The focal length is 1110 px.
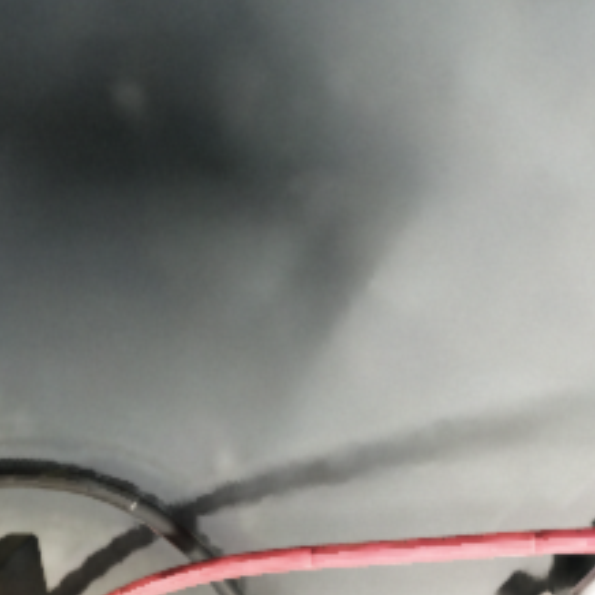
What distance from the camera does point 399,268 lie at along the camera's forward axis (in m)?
0.192

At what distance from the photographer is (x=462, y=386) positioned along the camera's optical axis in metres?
0.195

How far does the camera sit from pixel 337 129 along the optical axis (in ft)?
0.619

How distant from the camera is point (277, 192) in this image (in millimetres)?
192

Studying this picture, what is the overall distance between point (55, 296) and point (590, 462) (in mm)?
99

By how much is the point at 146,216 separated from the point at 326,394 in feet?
0.146

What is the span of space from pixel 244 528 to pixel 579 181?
0.284ft

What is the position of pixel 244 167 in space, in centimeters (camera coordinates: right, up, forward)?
(-0.9, 2.2, 19.1)

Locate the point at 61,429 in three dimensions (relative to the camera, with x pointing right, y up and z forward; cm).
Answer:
(-4.2, -2.4, 20.4)

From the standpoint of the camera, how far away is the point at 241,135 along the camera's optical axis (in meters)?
0.190

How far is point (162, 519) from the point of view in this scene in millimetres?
200

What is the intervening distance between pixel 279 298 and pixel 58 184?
0.043 meters

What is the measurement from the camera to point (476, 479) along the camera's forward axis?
198 mm

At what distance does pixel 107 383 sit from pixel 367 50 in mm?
74

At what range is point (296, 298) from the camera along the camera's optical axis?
0.195m

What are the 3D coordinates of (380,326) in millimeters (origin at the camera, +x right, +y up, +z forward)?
(15, -5, 194)

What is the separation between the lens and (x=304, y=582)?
0.205 meters
